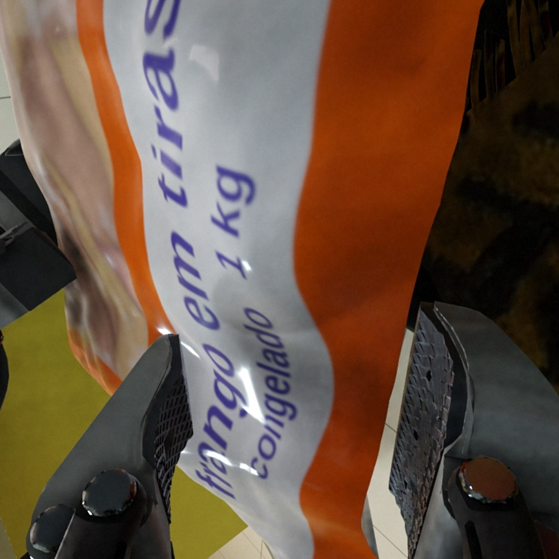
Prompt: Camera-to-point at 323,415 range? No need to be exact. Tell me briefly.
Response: It's roughly 13 centimetres from the lens.

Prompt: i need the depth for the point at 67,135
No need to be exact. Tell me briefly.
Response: Depth: 14 centimetres.

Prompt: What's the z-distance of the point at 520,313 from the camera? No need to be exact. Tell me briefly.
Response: That's 16 centimetres.

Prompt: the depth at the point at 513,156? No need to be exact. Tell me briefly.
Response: Roughly 16 centimetres from the viewpoint.

